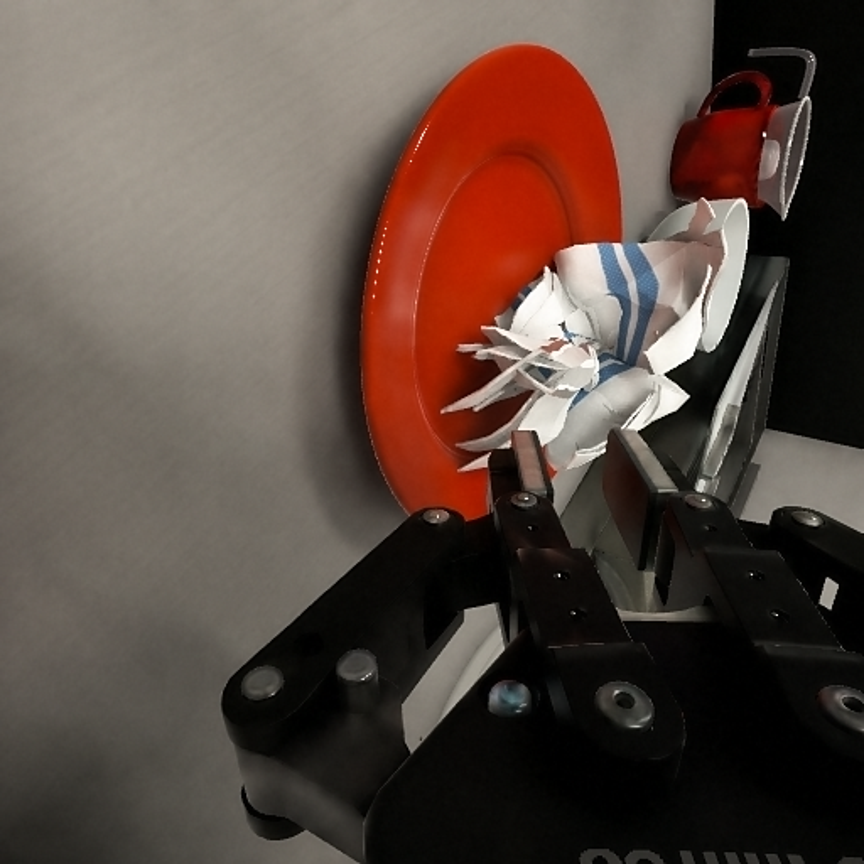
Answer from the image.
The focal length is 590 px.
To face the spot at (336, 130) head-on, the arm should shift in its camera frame up.
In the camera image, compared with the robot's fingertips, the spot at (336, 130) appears higher.
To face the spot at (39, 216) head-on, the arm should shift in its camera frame up.
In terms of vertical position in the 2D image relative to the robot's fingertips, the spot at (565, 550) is further down.
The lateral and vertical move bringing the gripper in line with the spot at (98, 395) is 146 mm left and 10 mm up.
